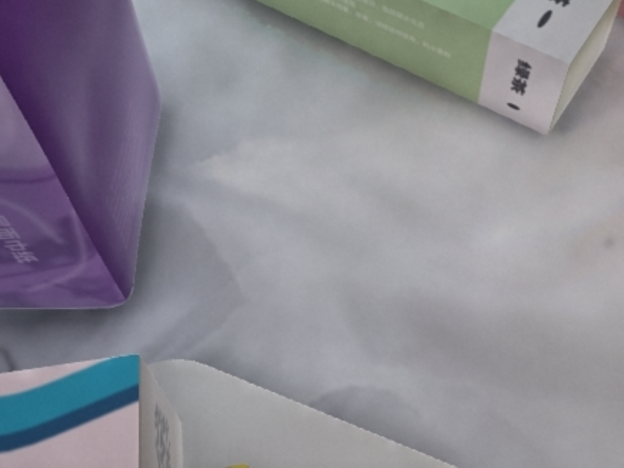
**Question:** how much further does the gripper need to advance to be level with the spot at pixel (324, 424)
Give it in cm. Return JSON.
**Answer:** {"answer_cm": 6.9}

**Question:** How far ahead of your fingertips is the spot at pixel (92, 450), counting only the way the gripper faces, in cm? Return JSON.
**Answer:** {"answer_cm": 1.8}

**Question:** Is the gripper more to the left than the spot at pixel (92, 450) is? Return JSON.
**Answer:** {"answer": false}

